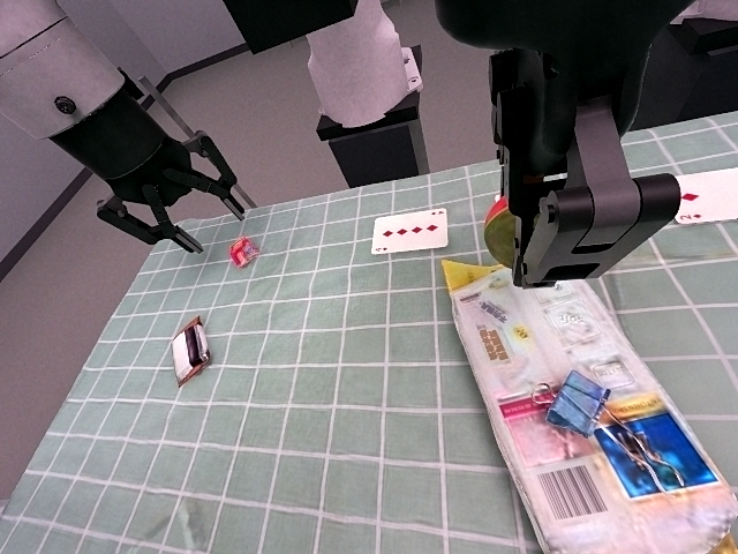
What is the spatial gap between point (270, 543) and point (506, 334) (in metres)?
0.239

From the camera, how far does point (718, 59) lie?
354 mm

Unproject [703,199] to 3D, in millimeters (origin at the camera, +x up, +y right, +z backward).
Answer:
(68, 293, -263)

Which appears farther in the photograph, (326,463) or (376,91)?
(376,91)

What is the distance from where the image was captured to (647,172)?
11.78 inches

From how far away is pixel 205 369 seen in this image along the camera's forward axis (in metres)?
0.338

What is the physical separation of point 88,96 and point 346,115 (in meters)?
0.329

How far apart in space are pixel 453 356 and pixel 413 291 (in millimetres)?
77

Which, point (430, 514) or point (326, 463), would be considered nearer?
point (430, 514)

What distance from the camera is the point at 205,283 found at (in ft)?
1.376

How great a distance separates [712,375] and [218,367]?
422mm

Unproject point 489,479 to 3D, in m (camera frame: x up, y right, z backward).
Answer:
(-0.143, 0.085, -0.212)

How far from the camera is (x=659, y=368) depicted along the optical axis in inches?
8.47

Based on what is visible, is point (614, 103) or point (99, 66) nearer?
point (614, 103)

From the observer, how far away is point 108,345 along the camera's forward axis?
16.14 inches

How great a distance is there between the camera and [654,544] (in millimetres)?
142

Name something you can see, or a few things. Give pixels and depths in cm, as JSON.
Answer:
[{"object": "red candy packet", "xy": [242, 254], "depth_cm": 41.3}, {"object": "playing card", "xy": [427, 231], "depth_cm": 34.0}, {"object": "blue binder clip", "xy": [585, 394], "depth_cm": 16.7}]

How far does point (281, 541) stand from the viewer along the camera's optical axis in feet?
0.751
